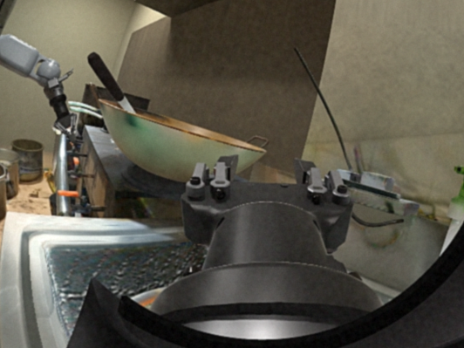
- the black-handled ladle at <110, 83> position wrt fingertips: 27 cm to the left / 9 cm up / 14 cm forward.
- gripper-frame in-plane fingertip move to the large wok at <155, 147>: 22 cm to the left / 5 cm down.
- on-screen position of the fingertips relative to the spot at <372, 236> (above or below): Above.
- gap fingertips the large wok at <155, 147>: 31 cm.
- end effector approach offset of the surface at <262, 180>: 36 cm.
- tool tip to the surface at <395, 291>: 40 cm.
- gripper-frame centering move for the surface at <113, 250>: 24 cm to the left / 18 cm down.
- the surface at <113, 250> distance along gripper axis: 4 cm.
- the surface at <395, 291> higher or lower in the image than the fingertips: Lower.
